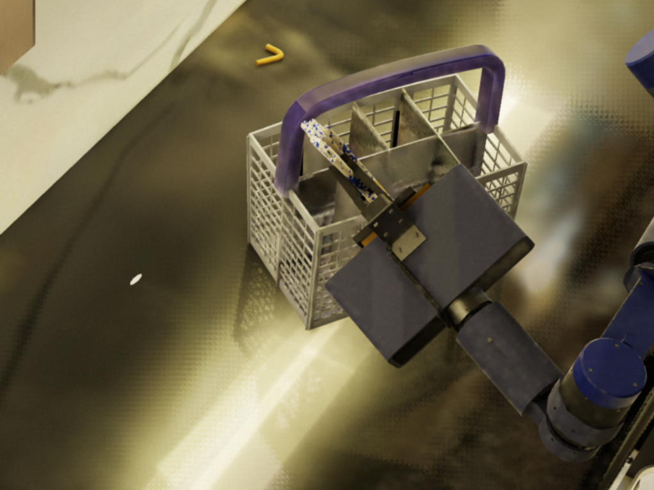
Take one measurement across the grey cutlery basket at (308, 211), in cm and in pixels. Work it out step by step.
Physical size ~ 25.6 cm
Edge pixels: (253, 247), (501, 103)
Apparent size = sqrt((501 - 253)**2 + (247 - 103)**2) = 287 px
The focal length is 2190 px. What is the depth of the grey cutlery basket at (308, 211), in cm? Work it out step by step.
Distance from the camera = focal length * physical size / apparent size = 2190 * 25.6 / 287 = 195.3 cm
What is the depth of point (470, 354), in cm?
173.2
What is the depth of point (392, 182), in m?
1.936
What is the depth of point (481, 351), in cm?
172.1
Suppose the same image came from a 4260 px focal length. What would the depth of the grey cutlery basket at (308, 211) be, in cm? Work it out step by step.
Distance from the camera = focal length * physical size / apparent size = 4260 * 25.6 / 287 = 380.0 cm
